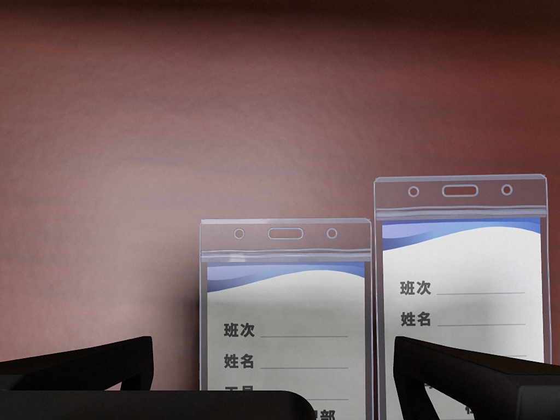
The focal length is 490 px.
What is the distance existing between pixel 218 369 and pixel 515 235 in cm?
13.3

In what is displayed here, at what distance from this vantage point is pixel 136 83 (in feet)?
0.67

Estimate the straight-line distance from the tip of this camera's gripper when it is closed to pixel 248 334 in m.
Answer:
0.04

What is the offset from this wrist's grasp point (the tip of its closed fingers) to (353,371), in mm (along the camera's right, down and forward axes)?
(32, 17, 36)

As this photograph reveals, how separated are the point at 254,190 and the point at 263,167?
0.01 metres

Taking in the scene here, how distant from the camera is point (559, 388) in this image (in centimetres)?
8.4

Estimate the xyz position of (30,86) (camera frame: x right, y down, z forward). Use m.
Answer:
(-0.104, -0.051, 0.203)

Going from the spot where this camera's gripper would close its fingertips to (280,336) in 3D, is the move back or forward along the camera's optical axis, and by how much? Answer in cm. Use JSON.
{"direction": "forward", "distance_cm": 3.7}

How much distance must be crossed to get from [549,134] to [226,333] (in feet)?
0.51

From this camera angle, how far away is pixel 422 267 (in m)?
0.20

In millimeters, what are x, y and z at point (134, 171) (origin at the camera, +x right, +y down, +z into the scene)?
(-61, -16, 203)

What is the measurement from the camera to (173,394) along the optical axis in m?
0.08

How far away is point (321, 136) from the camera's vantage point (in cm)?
20.2

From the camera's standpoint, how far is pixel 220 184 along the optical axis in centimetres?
20.2

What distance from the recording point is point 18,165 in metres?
0.20

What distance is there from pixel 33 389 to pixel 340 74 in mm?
160

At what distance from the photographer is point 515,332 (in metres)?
0.20

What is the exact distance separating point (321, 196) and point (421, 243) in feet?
0.15

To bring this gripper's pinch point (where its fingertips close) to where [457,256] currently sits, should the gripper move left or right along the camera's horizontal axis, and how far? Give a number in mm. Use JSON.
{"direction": "right", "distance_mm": 74}

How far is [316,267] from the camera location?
0.654ft

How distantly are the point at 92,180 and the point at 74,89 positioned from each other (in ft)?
0.13

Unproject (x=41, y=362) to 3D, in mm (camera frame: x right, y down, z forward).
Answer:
(-50, 32, 101)
